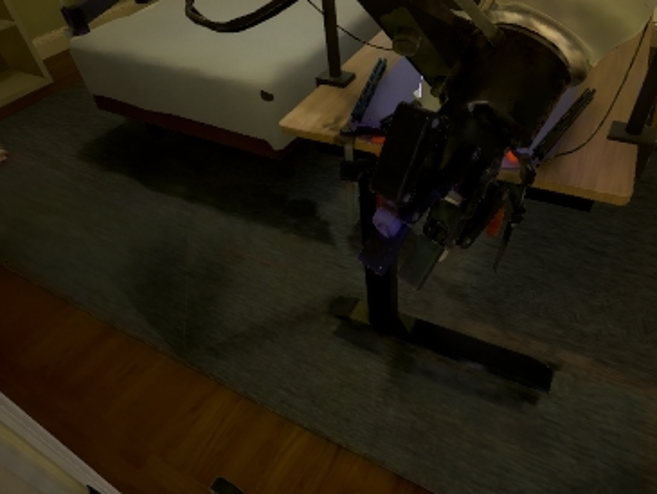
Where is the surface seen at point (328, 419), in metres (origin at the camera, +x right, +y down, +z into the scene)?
(0.002, 0.476, 1.299)

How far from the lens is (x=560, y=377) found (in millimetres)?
1303

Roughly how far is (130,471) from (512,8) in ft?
4.551

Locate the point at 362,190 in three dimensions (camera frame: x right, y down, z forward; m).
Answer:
(0.080, -0.130, 1.068)

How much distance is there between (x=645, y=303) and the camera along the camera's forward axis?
1445mm

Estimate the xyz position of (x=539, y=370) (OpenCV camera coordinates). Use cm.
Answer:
(58.2, 34.1, 125.4)

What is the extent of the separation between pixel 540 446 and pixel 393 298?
21.19 inches

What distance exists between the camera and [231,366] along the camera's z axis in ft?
4.777

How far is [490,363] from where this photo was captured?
1.276m

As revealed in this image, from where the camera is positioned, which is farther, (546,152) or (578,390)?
(578,390)

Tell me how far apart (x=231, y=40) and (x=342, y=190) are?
75.7 centimetres

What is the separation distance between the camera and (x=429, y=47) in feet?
1.145

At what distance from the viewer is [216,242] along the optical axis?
1.870m

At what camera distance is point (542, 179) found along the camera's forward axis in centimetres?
77.1

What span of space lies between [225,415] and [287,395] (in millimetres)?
178

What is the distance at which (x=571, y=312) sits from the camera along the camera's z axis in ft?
4.768

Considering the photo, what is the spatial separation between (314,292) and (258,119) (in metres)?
0.673

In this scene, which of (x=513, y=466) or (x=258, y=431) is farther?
(x=258, y=431)

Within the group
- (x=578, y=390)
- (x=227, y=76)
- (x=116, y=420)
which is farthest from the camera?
(x=227, y=76)

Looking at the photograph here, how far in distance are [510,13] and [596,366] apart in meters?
1.328

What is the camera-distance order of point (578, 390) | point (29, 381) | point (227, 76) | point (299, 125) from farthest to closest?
point (227, 76) → point (29, 381) → point (578, 390) → point (299, 125)

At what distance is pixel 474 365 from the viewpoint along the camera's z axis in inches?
51.03

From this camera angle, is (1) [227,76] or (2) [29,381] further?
(1) [227,76]
